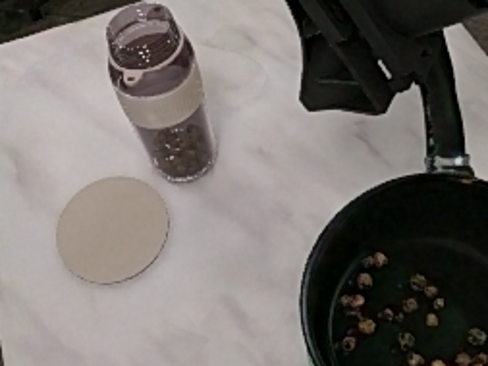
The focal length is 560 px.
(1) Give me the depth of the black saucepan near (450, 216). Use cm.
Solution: 42.9
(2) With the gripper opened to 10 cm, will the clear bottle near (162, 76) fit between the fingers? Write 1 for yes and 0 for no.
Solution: 1
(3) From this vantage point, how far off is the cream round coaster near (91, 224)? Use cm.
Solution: 54.7
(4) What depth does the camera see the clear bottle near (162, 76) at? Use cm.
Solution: 45.8
